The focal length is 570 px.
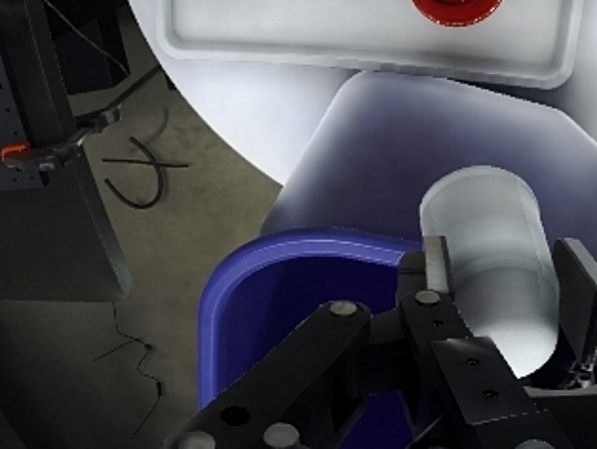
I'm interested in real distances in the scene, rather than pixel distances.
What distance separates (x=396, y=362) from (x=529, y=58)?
0.53 m

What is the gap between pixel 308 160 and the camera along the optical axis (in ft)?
1.29

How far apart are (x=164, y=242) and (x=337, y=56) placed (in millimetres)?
1277

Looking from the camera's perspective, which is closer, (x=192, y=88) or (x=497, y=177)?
(x=497, y=177)

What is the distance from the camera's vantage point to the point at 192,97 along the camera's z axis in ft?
2.13

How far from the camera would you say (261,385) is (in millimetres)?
97

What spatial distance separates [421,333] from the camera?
11.0 cm

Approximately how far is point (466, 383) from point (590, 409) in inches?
0.93

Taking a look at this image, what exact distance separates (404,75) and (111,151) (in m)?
1.22

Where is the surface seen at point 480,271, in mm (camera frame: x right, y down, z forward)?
(49, 13, 148)

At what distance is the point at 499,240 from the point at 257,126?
52.6 centimetres

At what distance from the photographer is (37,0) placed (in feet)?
1.58

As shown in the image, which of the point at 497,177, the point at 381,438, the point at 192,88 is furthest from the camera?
the point at 192,88

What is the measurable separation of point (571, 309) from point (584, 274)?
1.4 cm

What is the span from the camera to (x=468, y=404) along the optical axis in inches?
3.23

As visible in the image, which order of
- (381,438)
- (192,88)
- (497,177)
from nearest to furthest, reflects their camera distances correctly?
1. (497,177)
2. (381,438)
3. (192,88)

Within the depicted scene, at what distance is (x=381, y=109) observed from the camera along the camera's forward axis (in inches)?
17.77

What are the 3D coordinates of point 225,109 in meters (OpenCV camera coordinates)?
(-0.087, -0.132, 0.649)

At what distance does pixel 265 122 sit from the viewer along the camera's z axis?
2.133 ft

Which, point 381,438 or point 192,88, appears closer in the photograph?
point 381,438

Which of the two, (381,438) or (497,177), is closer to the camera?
(497,177)

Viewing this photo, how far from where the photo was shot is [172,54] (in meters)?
0.59

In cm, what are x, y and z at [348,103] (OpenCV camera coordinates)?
(4.3, -10.5, 48.4)
